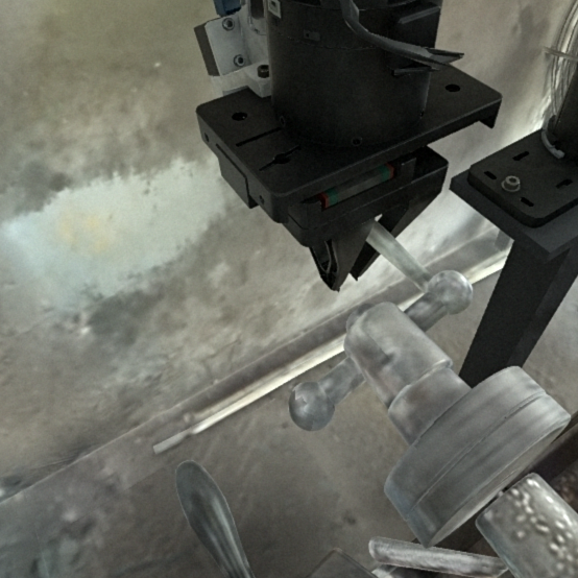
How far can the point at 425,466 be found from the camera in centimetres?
14.0

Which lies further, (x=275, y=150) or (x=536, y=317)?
(x=536, y=317)

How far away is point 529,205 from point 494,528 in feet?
0.89

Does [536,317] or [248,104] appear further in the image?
[536,317]

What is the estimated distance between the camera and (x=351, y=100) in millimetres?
158

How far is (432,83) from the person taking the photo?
19.4 centimetres

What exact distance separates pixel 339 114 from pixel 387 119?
0.02 m

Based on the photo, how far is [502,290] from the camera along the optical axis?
53.8 centimetres

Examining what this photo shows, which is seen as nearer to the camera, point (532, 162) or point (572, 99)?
point (572, 99)

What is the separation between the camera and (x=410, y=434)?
0.532 feet

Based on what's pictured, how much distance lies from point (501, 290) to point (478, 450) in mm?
447

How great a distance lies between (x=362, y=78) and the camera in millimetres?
152

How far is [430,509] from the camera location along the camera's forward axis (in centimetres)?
13.9

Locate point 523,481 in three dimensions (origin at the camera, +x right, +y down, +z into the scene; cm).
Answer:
(6.8, 5.6, 14.8)

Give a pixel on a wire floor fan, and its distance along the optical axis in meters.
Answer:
[559,53], 1.042 meters

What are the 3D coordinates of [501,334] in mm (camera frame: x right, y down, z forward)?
(243, 51, 577)

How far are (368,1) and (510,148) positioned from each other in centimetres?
29.8

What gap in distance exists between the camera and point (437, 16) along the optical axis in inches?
5.55
